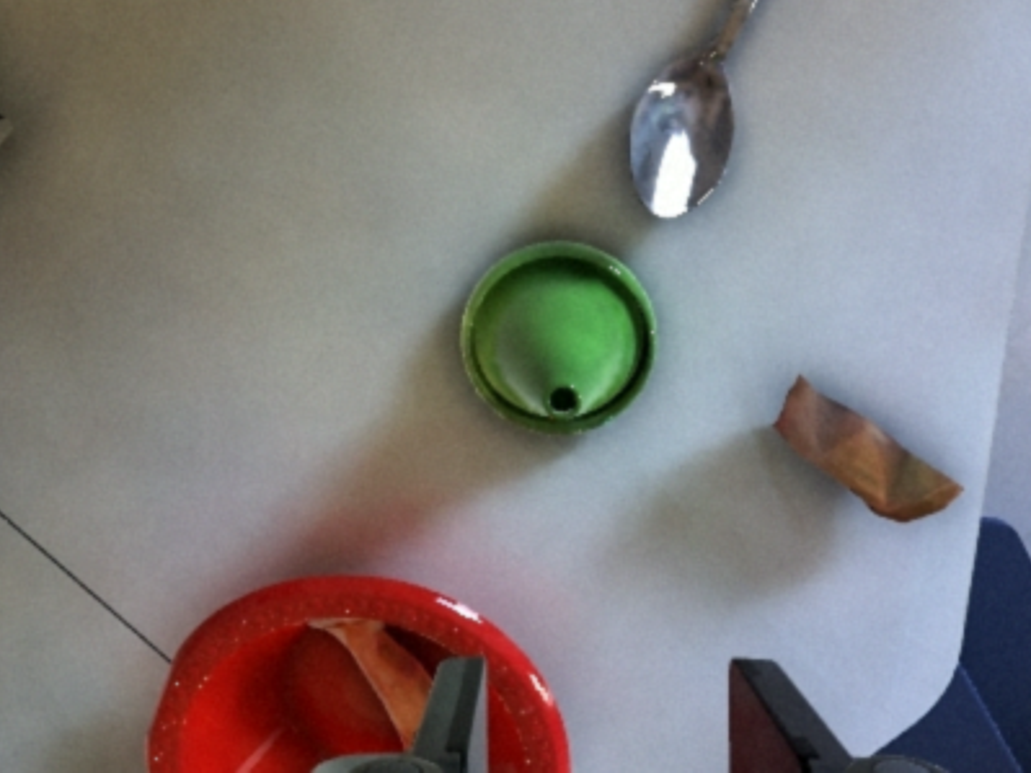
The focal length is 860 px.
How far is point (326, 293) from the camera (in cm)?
31.6
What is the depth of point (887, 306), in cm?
31.0
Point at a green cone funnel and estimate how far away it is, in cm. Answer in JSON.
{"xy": [533, 303], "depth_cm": 28.4}
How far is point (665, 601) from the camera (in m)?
0.338
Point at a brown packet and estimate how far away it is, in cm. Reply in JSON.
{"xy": [856, 464], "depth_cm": 29.9}
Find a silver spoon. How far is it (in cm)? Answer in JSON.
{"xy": [691, 138], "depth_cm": 29.3}
